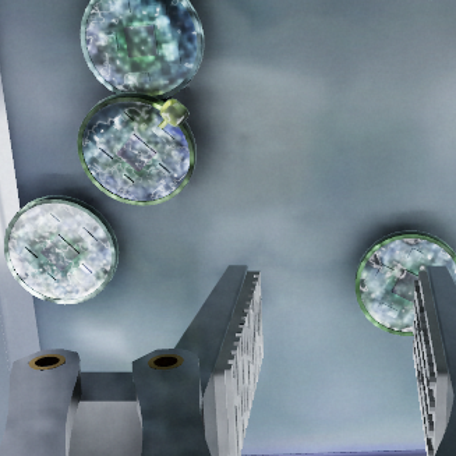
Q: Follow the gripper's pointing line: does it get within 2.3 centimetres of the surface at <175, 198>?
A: no
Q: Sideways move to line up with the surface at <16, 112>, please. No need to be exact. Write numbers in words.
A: left eight centimetres
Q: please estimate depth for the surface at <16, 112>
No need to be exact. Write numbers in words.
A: twenty-two centimetres
